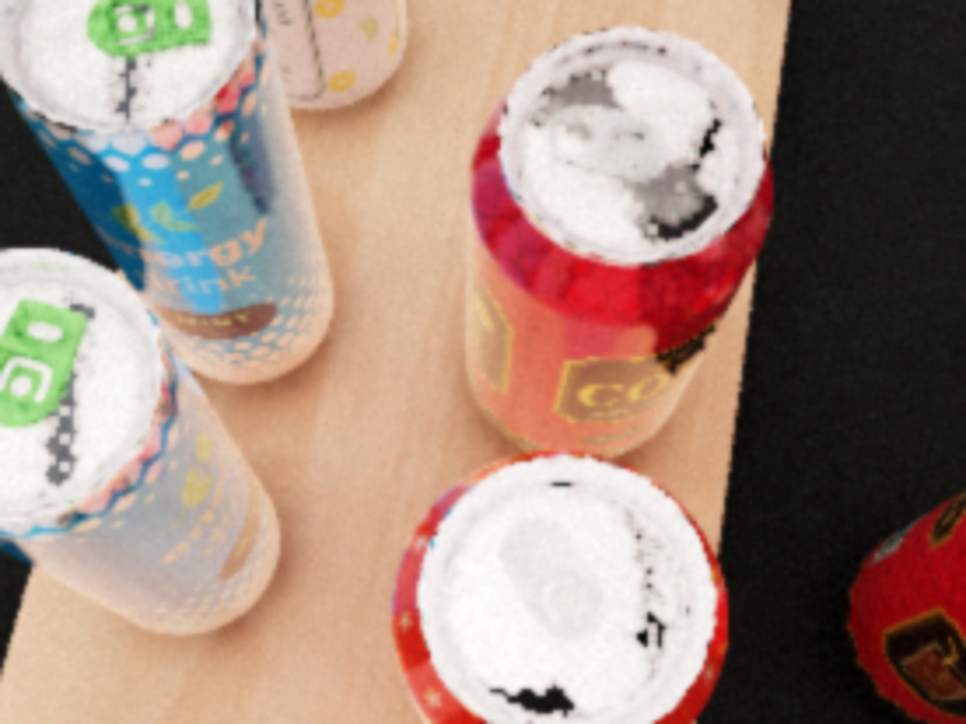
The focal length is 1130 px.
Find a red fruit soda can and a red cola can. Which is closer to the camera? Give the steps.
Red fruit soda can: pixel (558, 613), depth ~ 20.6 cm
Red cola can: pixel (586, 190), depth ~ 22.9 cm
Depths: 20.6 < 22.9
Closer to the camera: red fruit soda can
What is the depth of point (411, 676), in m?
0.21
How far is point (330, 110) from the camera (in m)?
0.37
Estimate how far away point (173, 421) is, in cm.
20.6
